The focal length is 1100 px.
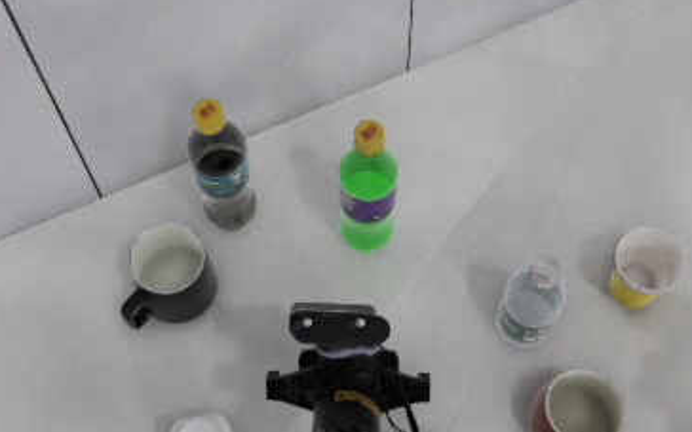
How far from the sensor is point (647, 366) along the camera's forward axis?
1.217 m

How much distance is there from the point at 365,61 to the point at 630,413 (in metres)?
0.491

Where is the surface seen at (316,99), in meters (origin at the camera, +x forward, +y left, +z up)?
(1.329, 0.036, 0.140)

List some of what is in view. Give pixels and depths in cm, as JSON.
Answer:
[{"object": "gray drink bottle", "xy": [229, 183], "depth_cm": 115.1}, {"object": "red mug", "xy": [580, 404], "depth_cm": 113.7}, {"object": "black mug", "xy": [183, 294], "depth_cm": 116.6}, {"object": "green soda bottle", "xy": [377, 176], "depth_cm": 109.8}, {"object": "water bottle", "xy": [544, 288], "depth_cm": 108.5}]

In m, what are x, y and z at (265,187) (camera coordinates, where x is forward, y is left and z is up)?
(1.304, 0.096, 0.034)

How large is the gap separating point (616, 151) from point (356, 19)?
355mm

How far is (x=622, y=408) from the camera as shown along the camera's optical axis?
1.121 metres

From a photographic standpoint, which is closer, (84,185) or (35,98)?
(35,98)

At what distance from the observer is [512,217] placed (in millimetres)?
1287

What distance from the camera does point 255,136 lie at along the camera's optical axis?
4.368 ft

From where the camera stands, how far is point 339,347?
92.4cm

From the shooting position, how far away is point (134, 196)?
4.264 feet

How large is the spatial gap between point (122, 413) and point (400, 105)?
0.489 m

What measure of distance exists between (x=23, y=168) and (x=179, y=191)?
20.0 centimetres

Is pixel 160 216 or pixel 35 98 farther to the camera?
pixel 160 216

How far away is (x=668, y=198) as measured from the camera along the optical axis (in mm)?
1296

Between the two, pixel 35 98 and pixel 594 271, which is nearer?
pixel 35 98

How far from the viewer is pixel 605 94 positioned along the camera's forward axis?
1.352m
